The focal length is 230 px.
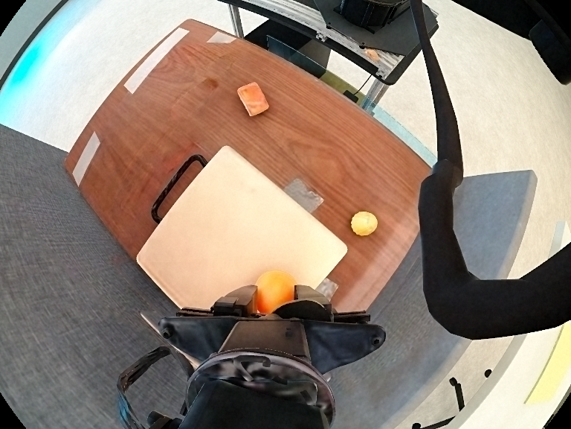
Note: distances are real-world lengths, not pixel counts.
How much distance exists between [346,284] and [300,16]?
44.9 cm

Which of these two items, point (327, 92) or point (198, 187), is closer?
point (198, 187)

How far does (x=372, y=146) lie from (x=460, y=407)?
159.5 cm

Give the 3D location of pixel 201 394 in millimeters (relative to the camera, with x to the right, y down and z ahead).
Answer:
(-17, 37, 36)

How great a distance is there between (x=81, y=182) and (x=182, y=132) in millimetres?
221

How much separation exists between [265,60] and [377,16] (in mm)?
206

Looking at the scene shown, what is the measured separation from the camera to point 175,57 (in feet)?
1.030

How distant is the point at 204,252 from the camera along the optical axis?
191 millimetres

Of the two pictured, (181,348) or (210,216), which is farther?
(210,216)

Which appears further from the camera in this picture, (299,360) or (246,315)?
(246,315)

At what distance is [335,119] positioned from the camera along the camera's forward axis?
30.3cm

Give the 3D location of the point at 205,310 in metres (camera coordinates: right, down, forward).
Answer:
(-0.043, 0.051, 0.112)

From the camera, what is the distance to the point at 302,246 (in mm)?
191

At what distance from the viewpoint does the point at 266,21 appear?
52.2 centimetres

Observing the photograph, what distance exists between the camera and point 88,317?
0.149 m

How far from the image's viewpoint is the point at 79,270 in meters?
0.185

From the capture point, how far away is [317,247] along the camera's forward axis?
0.191 m
